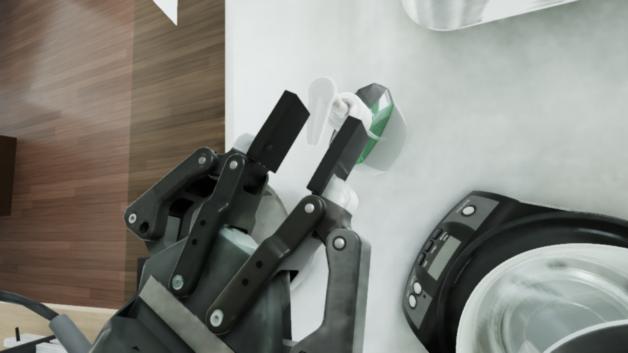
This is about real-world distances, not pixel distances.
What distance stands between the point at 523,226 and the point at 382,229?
13.0 centimetres

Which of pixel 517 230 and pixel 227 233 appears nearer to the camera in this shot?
pixel 227 233

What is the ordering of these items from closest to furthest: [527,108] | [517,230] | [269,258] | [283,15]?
[269,258] → [517,230] → [527,108] → [283,15]

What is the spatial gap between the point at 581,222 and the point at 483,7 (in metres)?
0.181

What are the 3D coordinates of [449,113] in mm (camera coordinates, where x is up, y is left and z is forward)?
(65, -139, 328)

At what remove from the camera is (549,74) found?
295 millimetres

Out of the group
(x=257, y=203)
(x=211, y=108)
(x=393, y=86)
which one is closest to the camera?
(x=257, y=203)

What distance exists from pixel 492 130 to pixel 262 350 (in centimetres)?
29.1

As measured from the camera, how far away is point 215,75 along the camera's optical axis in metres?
1.680

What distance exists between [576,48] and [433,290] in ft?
0.834

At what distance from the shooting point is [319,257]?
0.371 m

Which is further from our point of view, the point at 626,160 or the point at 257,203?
the point at 626,160

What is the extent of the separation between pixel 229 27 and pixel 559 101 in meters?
0.417

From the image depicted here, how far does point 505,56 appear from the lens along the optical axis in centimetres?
31.2

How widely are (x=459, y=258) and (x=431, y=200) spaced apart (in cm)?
7.3

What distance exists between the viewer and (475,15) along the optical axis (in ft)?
0.856

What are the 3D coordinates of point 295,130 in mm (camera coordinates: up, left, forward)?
(25, 10, 169)

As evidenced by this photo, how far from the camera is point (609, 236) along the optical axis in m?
0.232

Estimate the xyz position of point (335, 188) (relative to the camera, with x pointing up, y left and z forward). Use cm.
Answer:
(-0.5, -0.9, 13.7)

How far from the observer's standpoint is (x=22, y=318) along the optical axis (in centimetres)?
71.0

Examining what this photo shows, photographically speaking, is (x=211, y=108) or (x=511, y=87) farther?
(x=211, y=108)

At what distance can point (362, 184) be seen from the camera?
0.358 metres

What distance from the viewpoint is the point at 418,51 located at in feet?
1.138
